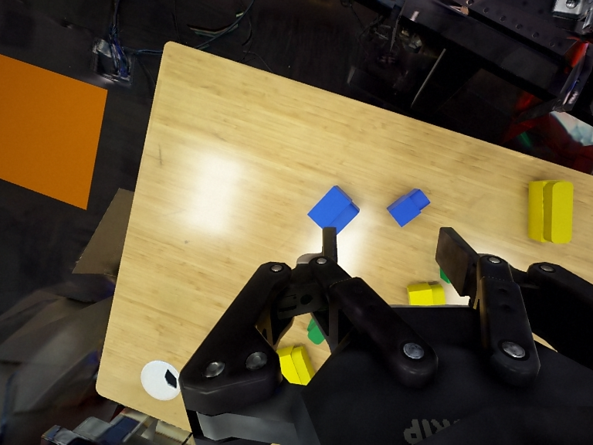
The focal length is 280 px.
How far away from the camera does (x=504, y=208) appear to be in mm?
434

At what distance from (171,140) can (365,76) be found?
0.90 meters

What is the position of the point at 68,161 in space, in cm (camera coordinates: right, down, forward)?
(-111.9, -30.4, 158.0)

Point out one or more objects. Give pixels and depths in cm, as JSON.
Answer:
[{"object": "yellow block", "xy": [557, 226], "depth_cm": 36.9}, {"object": "grommet cap", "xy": [152, 384], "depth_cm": 65.6}, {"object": "small blue toy block", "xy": [407, 213], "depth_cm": 41.5}]

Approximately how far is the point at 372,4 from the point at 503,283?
512 mm

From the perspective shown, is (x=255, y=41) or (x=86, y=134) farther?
(x=86, y=134)

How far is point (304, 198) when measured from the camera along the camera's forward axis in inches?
20.35

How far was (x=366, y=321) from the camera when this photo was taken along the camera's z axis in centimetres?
7.8

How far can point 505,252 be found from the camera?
17.45 inches

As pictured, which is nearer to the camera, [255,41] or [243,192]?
[243,192]

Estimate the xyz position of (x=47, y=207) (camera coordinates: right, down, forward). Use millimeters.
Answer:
(-1269, -79, 1655)

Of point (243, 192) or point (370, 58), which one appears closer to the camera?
point (243, 192)

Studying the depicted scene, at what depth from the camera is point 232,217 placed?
1.825 ft

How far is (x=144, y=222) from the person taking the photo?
1.980 ft

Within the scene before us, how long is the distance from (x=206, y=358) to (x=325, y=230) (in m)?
0.09

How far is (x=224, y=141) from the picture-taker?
21.19 inches

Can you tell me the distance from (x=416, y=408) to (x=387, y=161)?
1.500 ft

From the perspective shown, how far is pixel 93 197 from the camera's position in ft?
5.18
